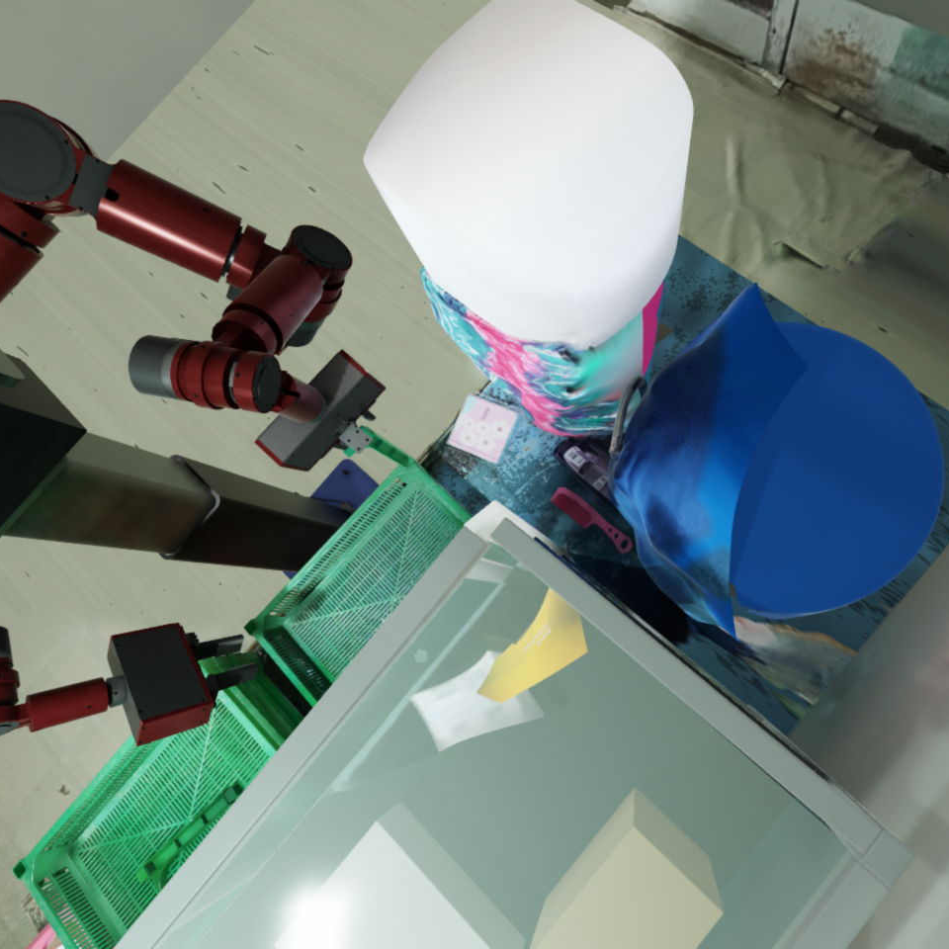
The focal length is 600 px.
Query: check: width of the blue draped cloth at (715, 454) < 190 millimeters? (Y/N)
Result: N
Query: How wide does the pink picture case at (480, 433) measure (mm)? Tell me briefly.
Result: Probably around 109 millimeters.
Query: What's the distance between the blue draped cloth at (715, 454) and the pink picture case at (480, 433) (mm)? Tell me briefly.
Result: Approximately 529 millimeters.
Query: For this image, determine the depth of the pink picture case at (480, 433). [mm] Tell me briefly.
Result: Around 1104 millimeters.
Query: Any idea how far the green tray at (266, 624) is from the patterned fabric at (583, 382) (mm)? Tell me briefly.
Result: About 716 millimeters, straight-line.
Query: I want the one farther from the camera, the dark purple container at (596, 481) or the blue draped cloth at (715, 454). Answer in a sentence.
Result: I'd go with the dark purple container.
